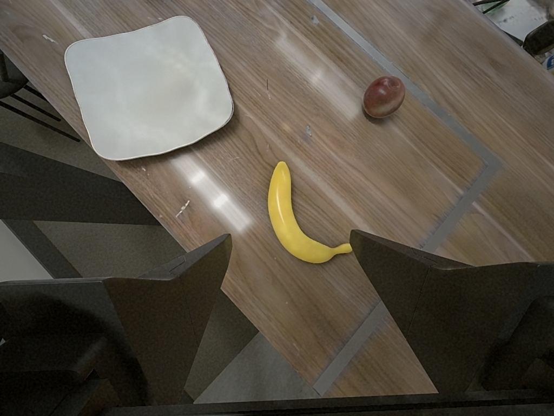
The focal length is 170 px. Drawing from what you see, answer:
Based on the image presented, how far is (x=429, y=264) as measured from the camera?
0.060m

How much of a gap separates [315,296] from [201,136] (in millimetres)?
292

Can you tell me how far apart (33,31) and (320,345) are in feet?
2.187

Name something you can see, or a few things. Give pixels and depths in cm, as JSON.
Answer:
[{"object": "white plate", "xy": [155, 108], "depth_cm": 26.1}, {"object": "yellow banana", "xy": [299, 247], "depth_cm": 22.1}]

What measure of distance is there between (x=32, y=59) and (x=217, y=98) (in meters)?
0.300

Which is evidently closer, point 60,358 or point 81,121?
point 60,358

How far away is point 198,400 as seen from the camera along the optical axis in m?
0.937

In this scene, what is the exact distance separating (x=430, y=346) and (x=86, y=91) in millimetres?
446

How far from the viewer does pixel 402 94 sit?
0.819 feet

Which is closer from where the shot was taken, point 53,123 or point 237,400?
point 237,400

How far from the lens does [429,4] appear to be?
33.6 cm

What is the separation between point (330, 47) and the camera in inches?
12.02

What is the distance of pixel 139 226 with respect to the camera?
1.081 meters

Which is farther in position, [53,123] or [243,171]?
[53,123]

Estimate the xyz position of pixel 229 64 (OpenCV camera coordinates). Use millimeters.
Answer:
(-83, -247, 286)

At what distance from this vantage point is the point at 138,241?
3.504ft

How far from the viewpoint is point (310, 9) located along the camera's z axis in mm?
313

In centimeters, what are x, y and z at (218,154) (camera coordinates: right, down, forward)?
(-9.3, -8.5, 26.3)
